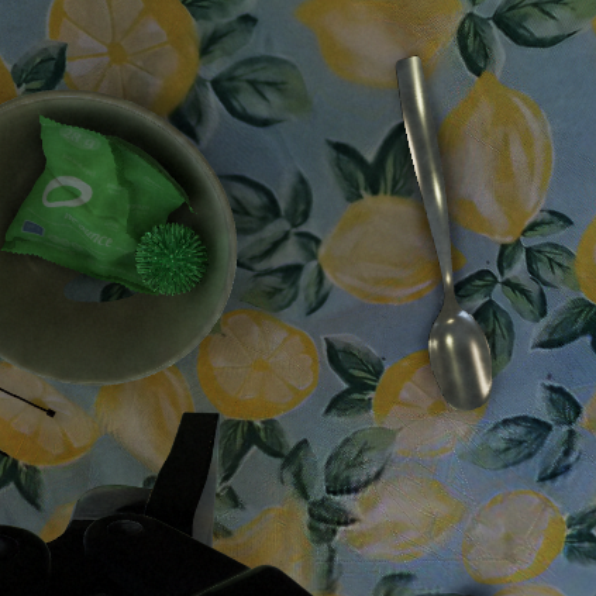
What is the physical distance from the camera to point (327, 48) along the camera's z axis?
0.426 m

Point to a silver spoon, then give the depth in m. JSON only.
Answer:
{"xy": [454, 333], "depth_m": 0.484}

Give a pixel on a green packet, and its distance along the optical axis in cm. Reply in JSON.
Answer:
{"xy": [96, 205], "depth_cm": 40.6}

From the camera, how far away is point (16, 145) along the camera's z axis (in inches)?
16.10

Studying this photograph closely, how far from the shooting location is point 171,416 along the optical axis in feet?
1.587

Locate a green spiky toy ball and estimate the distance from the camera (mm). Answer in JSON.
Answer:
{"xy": [154, 257], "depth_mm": 417}

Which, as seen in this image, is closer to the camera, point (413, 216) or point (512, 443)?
point (413, 216)

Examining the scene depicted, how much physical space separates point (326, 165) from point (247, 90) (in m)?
0.058

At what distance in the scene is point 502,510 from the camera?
532 mm

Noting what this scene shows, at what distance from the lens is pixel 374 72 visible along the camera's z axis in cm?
43.2

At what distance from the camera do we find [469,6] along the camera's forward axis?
1.387 ft

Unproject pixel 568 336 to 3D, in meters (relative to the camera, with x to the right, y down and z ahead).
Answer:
(0.168, 0.024, 0.490)

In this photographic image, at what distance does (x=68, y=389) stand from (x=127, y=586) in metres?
0.384

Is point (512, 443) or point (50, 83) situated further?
point (512, 443)

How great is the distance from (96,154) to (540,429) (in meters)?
0.321

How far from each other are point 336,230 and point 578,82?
0.154 meters

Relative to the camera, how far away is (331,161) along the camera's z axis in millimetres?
446

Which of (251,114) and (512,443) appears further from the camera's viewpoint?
(512,443)

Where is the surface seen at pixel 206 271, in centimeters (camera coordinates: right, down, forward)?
(-4.8, -1.4, 42.3)

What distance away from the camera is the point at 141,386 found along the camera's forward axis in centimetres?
46.9
